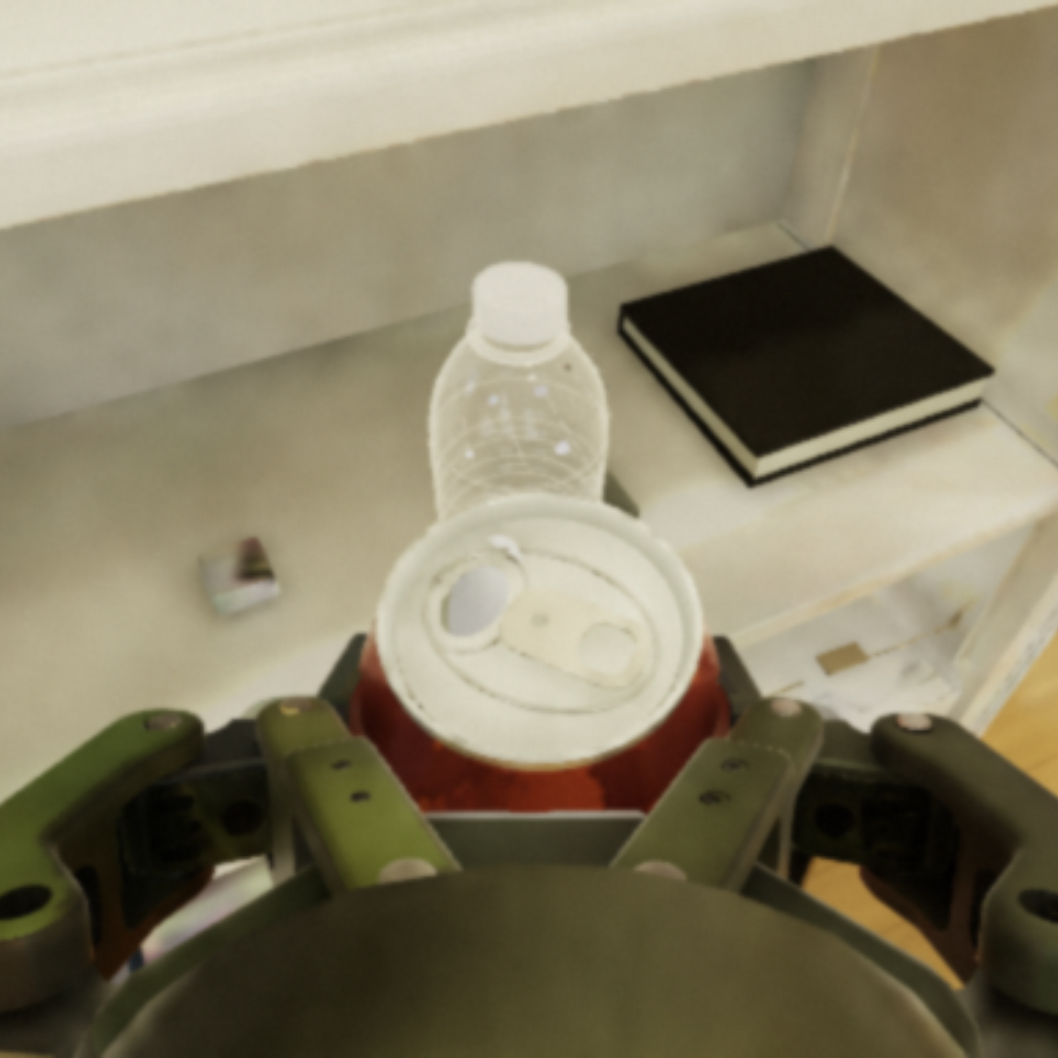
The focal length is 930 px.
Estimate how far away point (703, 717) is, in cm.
15.5
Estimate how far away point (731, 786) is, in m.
0.111
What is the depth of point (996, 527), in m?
0.485
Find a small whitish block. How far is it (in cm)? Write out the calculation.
Pixel: (243, 560)
Edges: (206, 587), (269, 566)
Apparent size = √((269 − 206)² + (587 − 566)²) = 66 px
True size ≈ 2.9 cm
Depth = focal length × true size ÷ apparent size = 930 × 2.9 ÷ 66 = 40.9 cm
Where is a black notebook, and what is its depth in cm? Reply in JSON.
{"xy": [861, 370], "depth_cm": 52.0}
